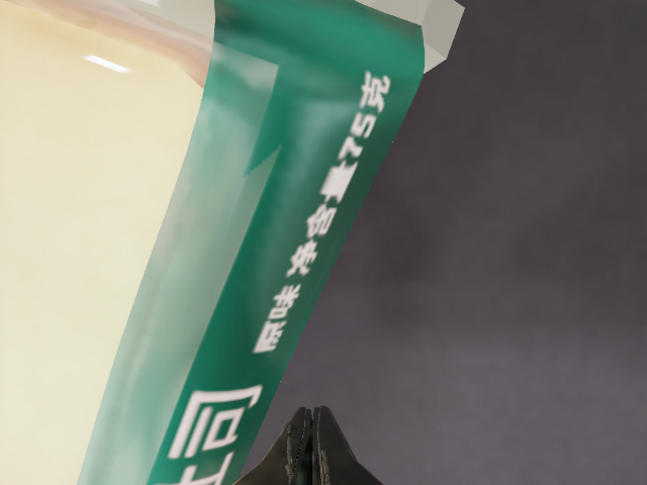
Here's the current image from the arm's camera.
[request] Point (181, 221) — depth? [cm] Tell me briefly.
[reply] Somewhere near 10.2 centimeters.
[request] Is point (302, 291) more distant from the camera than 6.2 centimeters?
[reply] yes
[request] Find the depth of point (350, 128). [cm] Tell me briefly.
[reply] I'd say 10.0 centimeters.
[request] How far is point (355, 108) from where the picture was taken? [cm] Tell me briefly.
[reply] It's about 9.9 centimeters away.
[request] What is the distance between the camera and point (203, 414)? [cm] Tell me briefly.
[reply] It's roughly 11.6 centimeters from the lens.
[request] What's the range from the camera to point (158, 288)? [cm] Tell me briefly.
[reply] Somewhere near 10.7 centimeters.
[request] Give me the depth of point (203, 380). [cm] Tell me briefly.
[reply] Close to 11.2 centimeters.
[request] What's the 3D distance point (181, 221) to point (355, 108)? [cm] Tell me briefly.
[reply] It comes to 3.1 centimeters.
